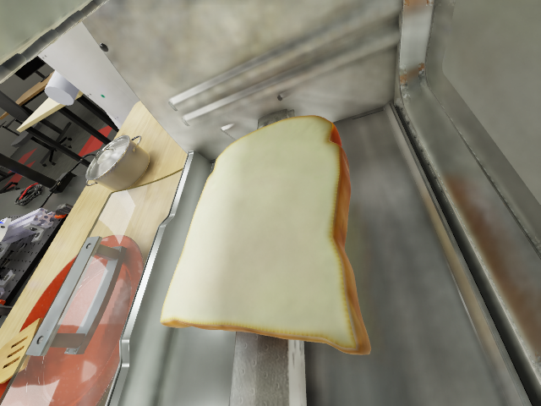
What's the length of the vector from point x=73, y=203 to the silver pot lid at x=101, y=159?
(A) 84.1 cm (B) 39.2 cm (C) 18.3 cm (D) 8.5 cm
B
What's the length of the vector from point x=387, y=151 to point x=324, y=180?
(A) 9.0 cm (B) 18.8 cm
A
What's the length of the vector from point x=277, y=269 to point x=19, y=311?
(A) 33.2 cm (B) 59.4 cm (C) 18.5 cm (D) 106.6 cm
B
